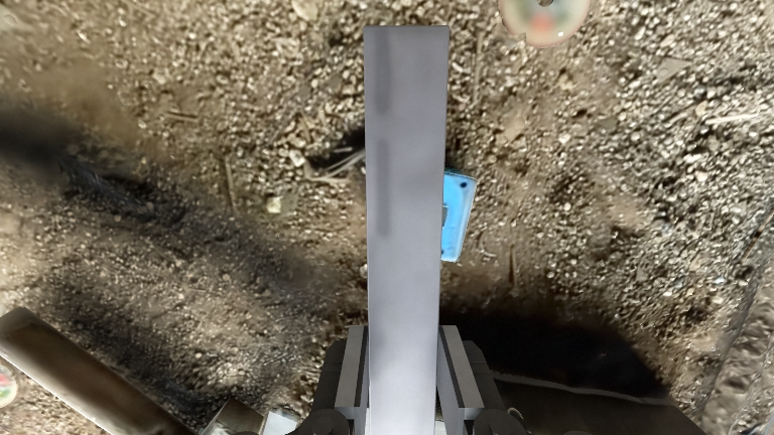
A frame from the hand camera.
> How would you describe where the hammer at <84, 395> is, relative to the fingers, on all three gripper axes? Give it in millimeters. Answer in JSON. Use signs: + is right and down and forward.
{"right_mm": -240, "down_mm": 126, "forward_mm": 105}
